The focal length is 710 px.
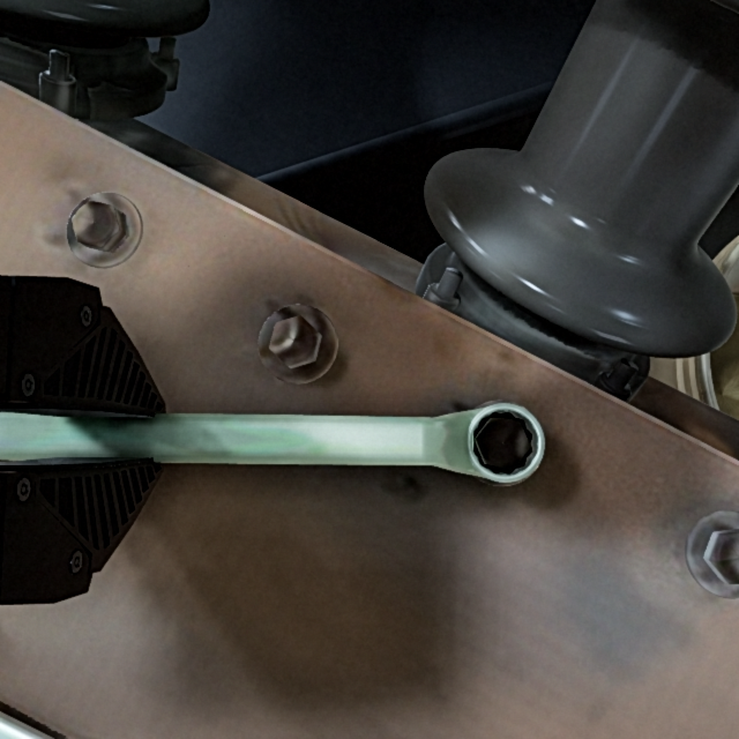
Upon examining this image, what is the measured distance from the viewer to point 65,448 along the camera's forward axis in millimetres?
198

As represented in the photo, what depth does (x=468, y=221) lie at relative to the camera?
24.1cm

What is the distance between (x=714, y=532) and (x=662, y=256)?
94mm

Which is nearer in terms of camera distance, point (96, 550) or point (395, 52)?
point (96, 550)

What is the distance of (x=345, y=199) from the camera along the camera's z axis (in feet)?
2.18

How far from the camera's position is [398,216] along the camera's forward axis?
758mm

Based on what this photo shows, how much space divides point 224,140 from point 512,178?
1.373 feet

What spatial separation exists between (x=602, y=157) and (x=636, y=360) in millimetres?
94

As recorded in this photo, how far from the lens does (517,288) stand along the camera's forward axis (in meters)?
0.23

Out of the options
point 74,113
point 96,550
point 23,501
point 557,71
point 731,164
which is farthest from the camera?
point 557,71

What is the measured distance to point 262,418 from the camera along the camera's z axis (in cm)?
19.7

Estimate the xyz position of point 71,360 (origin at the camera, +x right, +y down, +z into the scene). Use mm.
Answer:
(-66, -2, 157)

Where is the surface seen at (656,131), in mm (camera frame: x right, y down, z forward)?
(88, -73, 217)

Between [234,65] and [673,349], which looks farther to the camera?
[234,65]

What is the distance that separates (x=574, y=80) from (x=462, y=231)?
0.06 metres

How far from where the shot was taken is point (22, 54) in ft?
0.92

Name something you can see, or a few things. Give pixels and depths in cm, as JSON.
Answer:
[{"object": "flange bolt", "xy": [102, 217], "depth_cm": 22.1}]

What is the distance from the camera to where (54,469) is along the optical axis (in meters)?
0.15
